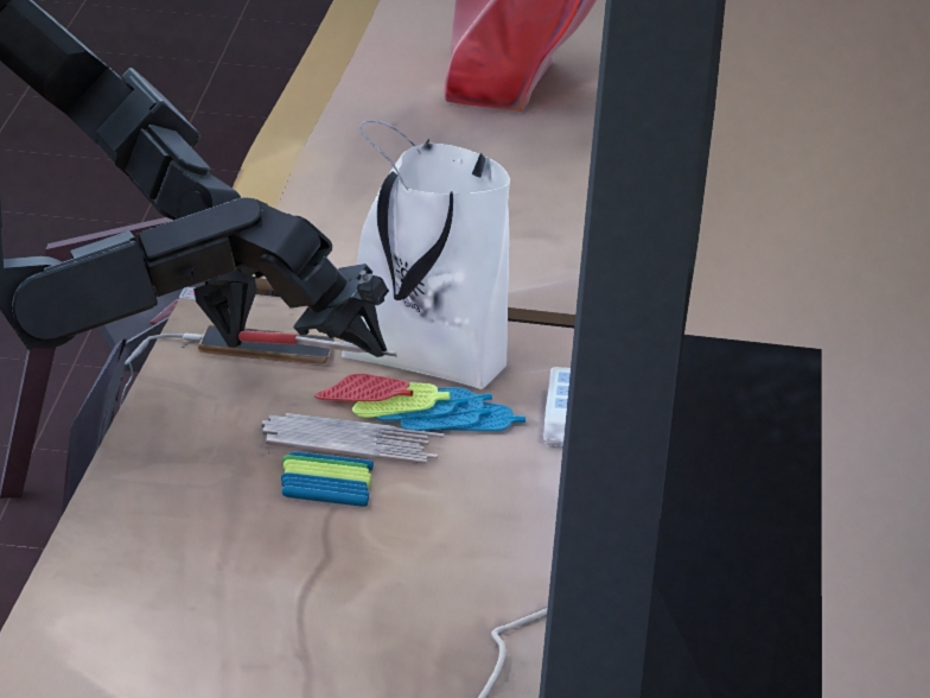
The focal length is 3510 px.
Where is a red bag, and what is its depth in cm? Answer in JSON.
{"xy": [513, 14], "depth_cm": 562.0}
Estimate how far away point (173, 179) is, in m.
4.479
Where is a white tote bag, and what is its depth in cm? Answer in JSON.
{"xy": [448, 331], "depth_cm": 449.0}
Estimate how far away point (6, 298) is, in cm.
414.3
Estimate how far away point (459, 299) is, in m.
4.470
